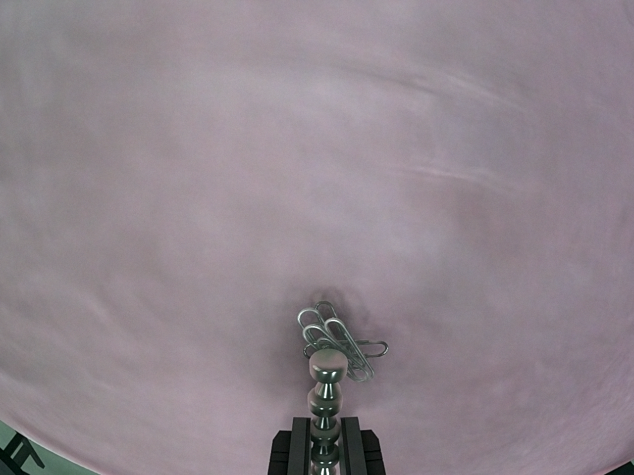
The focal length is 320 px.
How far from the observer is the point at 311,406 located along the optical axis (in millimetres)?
97

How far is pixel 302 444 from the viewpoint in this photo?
94 mm

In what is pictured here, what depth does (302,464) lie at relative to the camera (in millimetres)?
86

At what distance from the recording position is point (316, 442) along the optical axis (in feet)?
0.33

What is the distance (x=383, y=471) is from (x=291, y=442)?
0.03m

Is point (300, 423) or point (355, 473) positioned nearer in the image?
point (355, 473)

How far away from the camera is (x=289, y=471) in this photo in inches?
3.26

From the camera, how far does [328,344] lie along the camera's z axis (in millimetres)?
104

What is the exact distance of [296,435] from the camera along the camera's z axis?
0.322 feet

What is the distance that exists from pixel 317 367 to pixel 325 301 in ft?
0.07

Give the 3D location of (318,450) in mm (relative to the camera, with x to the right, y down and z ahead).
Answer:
(0, 81, 104)

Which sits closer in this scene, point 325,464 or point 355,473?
point 355,473

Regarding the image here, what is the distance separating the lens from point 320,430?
10.1 centimetres

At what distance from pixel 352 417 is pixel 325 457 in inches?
0.82

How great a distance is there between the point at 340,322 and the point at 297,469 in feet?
0.17

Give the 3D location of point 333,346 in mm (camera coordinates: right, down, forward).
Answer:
(5, 36, 102)
